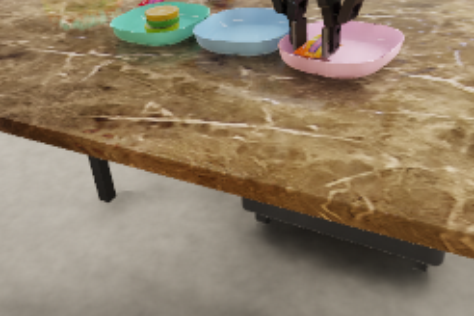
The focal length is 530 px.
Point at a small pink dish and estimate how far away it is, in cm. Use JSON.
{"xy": [355, 39], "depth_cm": 66.9}
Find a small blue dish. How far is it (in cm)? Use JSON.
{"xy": [230, 33], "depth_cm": 73.8}
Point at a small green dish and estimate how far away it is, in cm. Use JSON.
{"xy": [133, 26], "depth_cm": 80.6}
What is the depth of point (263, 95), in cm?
57.3
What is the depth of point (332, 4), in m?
0.582
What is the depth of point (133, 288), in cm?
137.0
